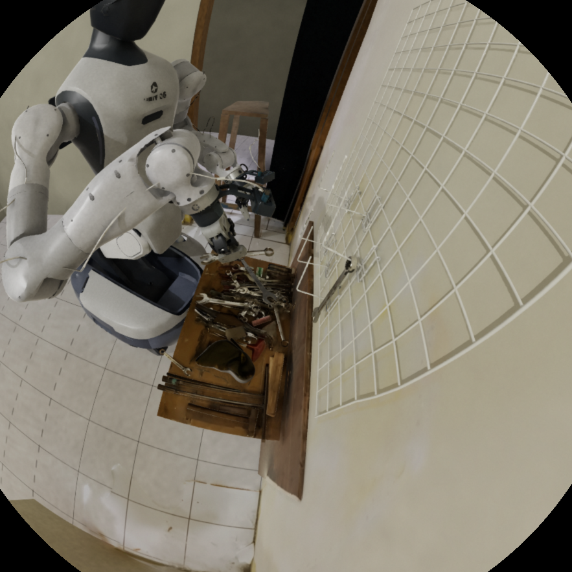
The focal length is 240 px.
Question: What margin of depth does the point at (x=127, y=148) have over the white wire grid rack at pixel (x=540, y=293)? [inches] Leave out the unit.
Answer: 11.9

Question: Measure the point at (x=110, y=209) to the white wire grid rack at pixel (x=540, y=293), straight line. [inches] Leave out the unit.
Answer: 18.2

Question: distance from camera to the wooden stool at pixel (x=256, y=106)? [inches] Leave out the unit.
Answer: 47.2

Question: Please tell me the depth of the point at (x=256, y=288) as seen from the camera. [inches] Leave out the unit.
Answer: 34.5

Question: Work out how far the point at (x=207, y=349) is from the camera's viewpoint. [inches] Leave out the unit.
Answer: 27.2

